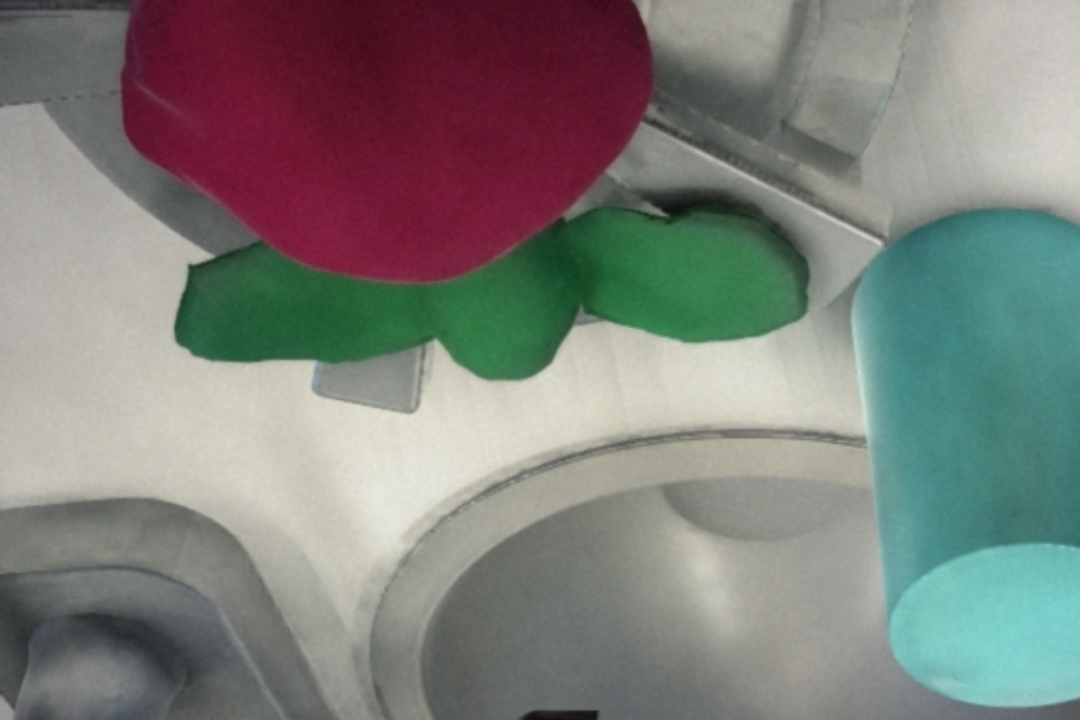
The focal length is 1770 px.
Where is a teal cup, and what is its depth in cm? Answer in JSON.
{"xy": [1050, 594], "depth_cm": 25.0}
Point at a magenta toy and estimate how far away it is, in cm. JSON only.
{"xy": [334, 142], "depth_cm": 19.4}
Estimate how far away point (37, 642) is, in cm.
34.5
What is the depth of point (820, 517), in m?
0.436
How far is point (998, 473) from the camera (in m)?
0.249
